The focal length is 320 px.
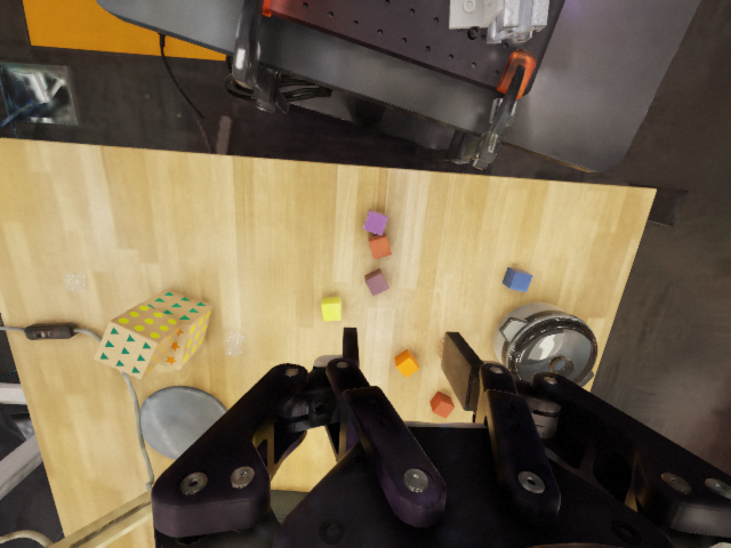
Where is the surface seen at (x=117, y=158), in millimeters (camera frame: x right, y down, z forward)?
(-314, -146, 405)

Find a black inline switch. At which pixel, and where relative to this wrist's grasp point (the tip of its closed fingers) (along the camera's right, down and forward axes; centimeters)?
(39,331), offset (-47.7, 4.3, 28.0)

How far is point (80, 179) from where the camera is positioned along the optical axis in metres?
0.412

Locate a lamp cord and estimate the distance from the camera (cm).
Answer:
(152, 476), 45.4 cm

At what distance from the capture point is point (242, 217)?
43.1 centimetres

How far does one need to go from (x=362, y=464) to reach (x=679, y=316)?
1.800m

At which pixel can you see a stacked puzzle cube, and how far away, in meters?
(138, 336), 0.345 meters

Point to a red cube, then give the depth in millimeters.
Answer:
(378, 249), 423 millimeters

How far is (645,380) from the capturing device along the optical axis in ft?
4.640

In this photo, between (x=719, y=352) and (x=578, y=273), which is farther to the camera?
(x=719, y=352)

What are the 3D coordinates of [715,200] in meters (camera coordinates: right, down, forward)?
(1.291, -0.272, 1.184)

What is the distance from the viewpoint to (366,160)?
1.112 metres

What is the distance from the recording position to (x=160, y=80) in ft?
3.361

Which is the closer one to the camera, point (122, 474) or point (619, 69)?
point (619, 69)

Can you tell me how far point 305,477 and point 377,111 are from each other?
0.837 metres

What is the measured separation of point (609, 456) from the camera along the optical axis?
0.339ft

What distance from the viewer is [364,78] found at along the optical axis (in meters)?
0.348

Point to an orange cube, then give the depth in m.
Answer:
(404,363), 0.476 m

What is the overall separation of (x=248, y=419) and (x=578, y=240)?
1.642 feet

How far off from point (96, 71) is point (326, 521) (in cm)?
144.2

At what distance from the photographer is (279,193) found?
0.423 m

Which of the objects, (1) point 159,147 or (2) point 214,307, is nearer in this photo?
(2) point 214,307
